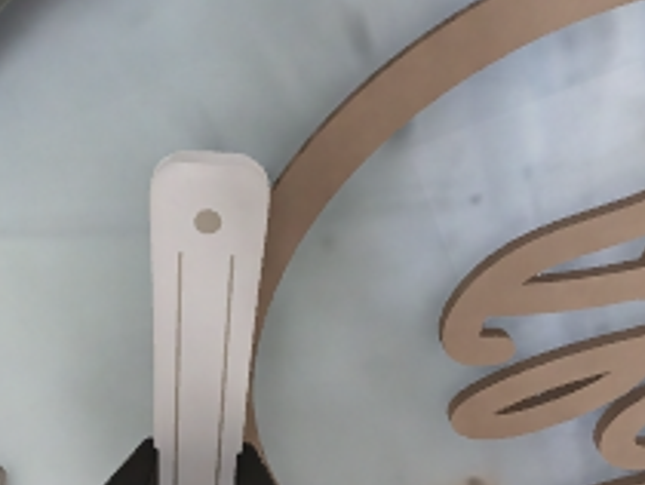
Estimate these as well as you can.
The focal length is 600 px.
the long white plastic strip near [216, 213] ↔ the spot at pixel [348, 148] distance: 3.4 cm
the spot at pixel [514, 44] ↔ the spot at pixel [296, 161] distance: 3.9 cm
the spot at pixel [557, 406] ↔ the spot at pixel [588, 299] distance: 2.8 cm
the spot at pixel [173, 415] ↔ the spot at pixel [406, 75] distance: 6.7 cm
